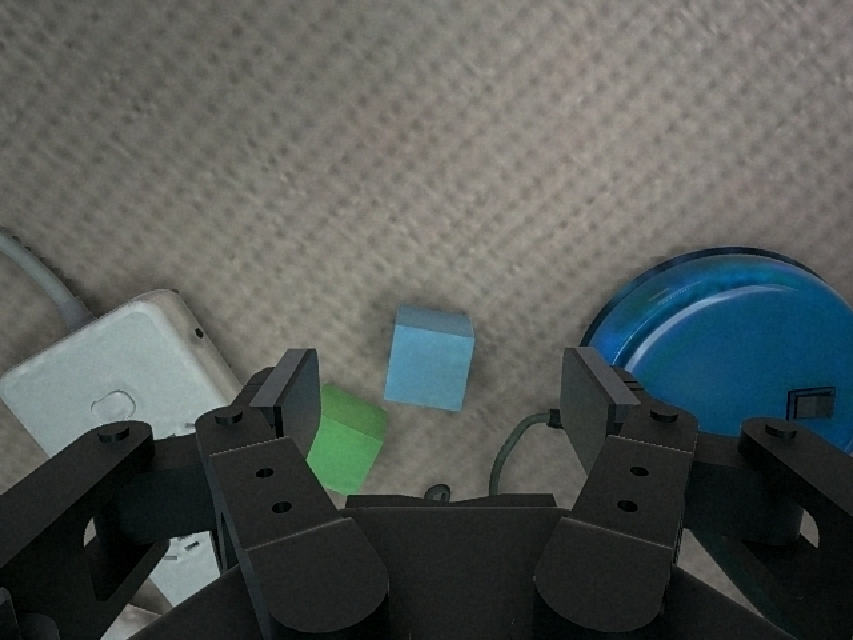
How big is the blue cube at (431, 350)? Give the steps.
Actual size ≈ 4.6 cm
Opposite edges: (422, 405), (438, 310)
Apparent size = √((438 - 422)² + (405 - 310)²) = 96 px
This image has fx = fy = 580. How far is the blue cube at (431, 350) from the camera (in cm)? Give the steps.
Depth = focal length × actual size / apparent size = 580 × 4.6 / 96 = 27.8 cm
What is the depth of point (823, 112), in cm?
25.5
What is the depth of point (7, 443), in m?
0.305
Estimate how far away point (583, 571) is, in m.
0.058
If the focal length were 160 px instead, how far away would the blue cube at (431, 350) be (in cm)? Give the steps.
Depth = focal length × actual size / apparent size = 160 × 4.6 / 96 = 7.7 cm
